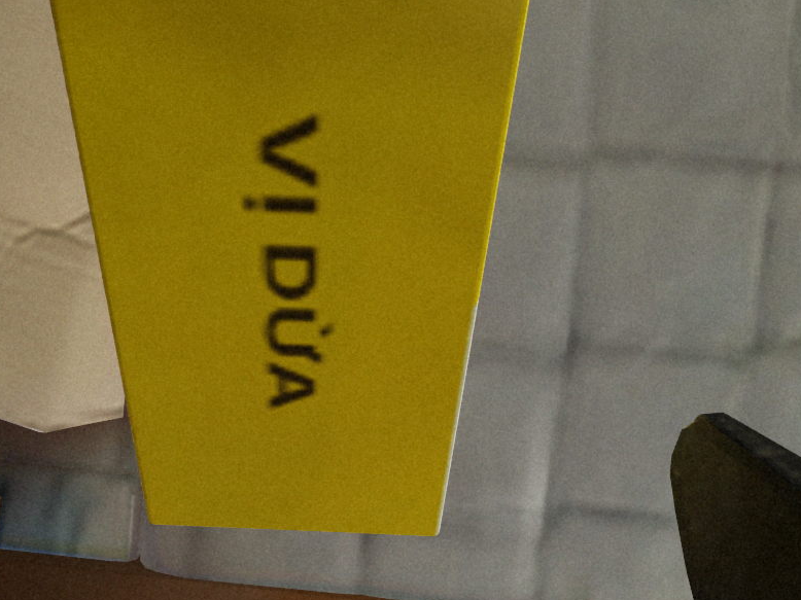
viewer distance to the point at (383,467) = 19.4 cm
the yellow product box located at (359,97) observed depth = 13.6 cm
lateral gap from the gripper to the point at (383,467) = right by 1.1 cm
